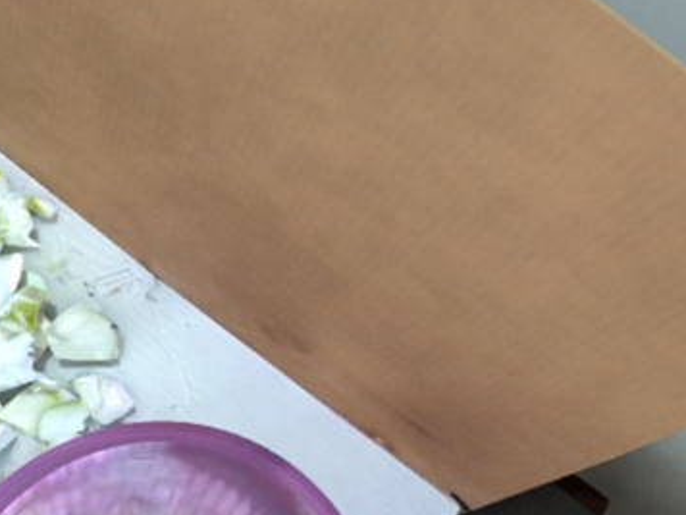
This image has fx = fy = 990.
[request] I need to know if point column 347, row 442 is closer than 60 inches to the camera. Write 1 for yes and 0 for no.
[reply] 1
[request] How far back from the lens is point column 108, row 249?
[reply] Maybe 34.5 inches.
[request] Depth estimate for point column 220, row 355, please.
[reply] It's roughly 34.4 inches from the lens.
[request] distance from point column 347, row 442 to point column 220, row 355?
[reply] 5.3 inches
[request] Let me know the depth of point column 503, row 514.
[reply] Estimated at 34.8 inches.
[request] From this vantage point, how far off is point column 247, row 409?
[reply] Around 34.0 inches.
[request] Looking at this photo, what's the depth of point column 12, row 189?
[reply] Its depth is about 34.2 inches.
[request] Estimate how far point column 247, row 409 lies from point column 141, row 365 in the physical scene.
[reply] They're about 3.9 inches apart.
